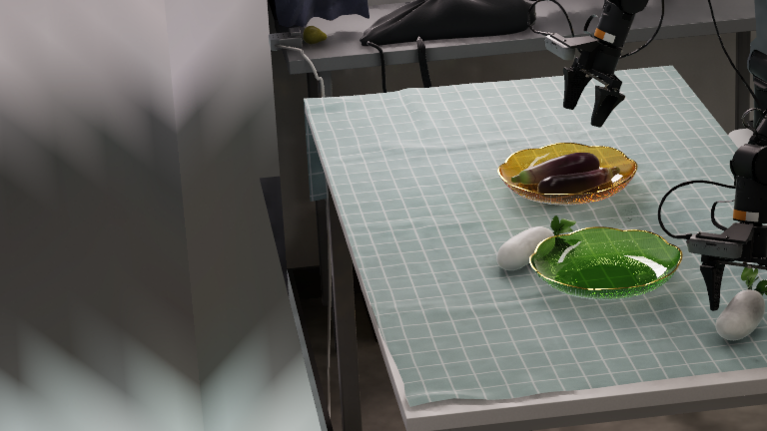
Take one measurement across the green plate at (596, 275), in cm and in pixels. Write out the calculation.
Actual size ≈ 24.2 cm
Opposite edges: (529, 257), (676, 268)
Size in pixels = √((676 − 529)² + (268 − 257)²) = 147 px
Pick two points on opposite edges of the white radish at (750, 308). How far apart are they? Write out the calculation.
Actual size ≈ 5.4 cm
Opposite edges: (732, 298), (762, 315)
Size in pixels = √((762 − 732)² + (315 − 298)²) = 34 px
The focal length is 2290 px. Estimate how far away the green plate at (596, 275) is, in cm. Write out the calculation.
Depth = focal length × actual size ÷ size in pixels = 2290 × 24.2 ÷ 147 = 377.0 cm
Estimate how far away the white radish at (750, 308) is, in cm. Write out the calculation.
Depth = focal length × actual size ÷ size in pixels = 2290 × 5.4 ÷ 34 = 363.7 cm
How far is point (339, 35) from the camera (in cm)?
508.3
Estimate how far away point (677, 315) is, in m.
3.63
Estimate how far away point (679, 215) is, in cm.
400.0
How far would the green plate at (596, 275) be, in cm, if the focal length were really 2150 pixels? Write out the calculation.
Depth = focal length × actual size ÷ size in pixels = 2150 × 24.2 ÷ 147 = 353.9 cm
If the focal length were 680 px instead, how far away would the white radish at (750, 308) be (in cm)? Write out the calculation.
Depth = focal length × actual size ÷ size in pixels = 680 × 5.4 ÷ 34 = 108.0 cm
